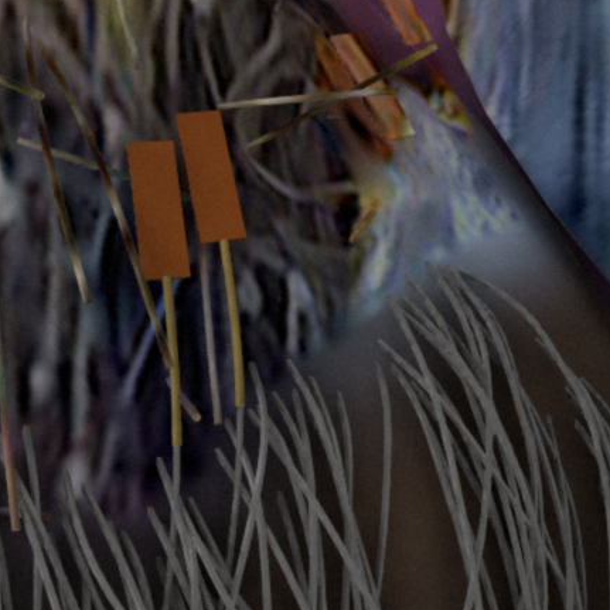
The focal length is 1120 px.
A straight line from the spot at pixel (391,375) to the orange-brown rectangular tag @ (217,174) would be 1.9 inches long.
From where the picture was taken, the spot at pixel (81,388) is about 7.4 inches away.
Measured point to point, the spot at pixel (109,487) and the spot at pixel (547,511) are 3.2 inches apart.
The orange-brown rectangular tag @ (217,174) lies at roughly 8.0 inches from the camera.
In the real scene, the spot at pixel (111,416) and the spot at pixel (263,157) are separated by 2.5 inches, point to point.
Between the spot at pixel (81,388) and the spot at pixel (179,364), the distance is 0.7 inches.
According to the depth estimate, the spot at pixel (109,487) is 7.2 inches from the camera.
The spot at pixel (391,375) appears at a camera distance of 8.2 inches.
